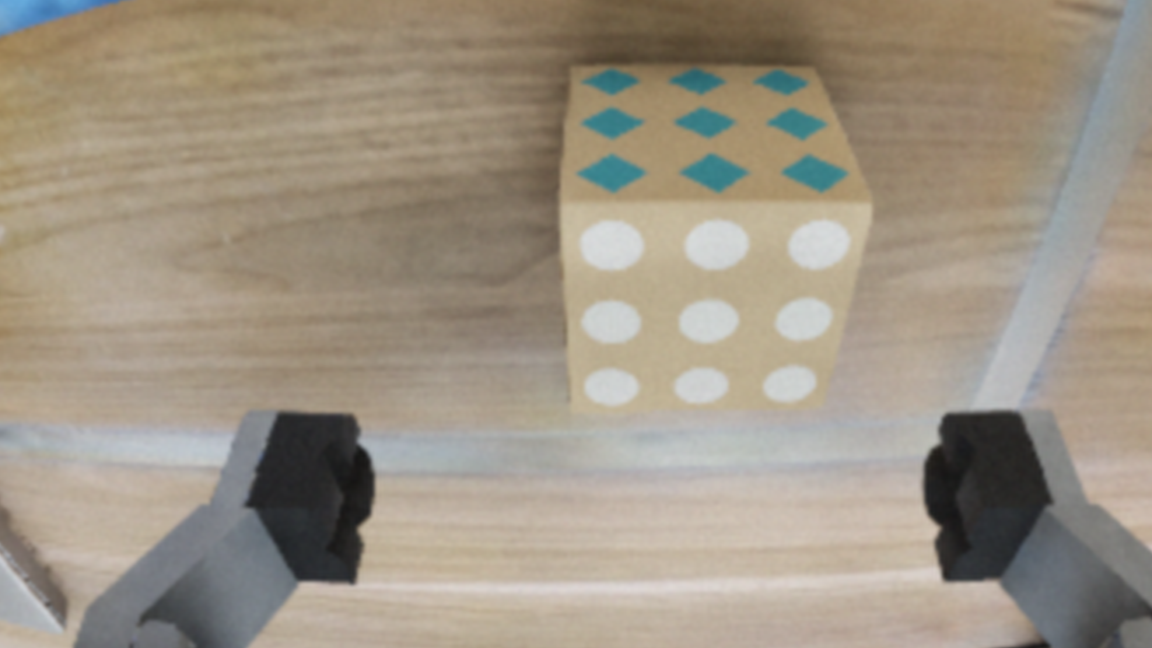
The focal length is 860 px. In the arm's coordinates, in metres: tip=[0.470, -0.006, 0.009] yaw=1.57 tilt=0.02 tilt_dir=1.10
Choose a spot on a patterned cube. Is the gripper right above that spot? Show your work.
Patterned cube: pixel (740, 243)
Where the gripper would land: (641, 213)
Error right in the image ≈ 0.018 m
Error up in the image ≈ -0.007 m
Image right, in the arm's axes = (cos(yaw), sin(yaw)) = (cos(1.57), sin(1.57)) = (0.001, 1.000)
Image up, in the arm's axes = (-sin(yaw), cos(yaw)) = (-1.000, 0.001)
Move = error right × image right + error up × image up = 0.018 × (0.001, 1.000) + (-0.007) × (-1.000, 0.001) = (0.007, 0.018) m
New position = tip + move = (0.470, -0.006) + (0.007, 0.018) = (0.477, 0.012) m
Distance to move = √(0.007² + 0.018²) = 0.019 m
Lined up (within 0.02 m)? 0.019 < 0.02, so yes
